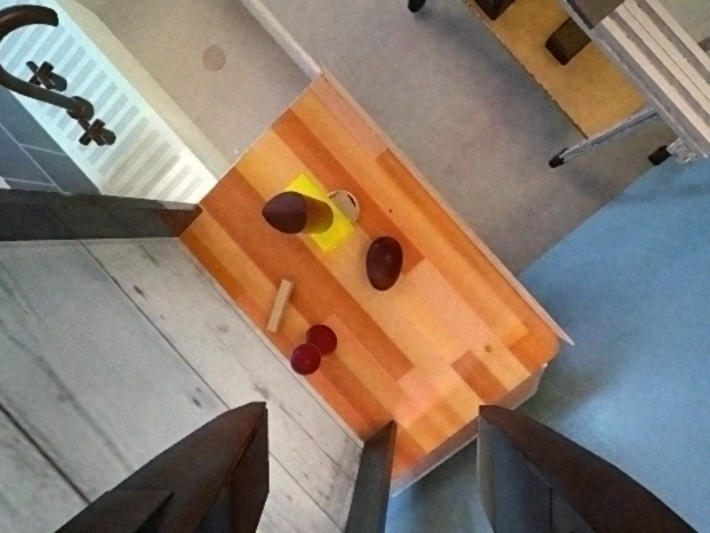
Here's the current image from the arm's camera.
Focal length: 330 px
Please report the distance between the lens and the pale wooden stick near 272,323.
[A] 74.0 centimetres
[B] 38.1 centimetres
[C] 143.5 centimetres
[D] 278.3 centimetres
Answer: B
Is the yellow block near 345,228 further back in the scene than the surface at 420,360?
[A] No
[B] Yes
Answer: A
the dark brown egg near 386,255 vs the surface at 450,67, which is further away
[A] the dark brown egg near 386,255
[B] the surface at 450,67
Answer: B
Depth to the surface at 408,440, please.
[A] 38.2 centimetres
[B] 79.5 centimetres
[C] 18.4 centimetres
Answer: A
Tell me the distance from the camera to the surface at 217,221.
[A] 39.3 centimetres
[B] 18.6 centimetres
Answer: A
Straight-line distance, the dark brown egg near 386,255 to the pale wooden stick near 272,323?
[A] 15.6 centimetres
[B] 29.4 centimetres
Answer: A
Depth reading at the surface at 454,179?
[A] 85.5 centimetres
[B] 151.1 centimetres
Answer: A
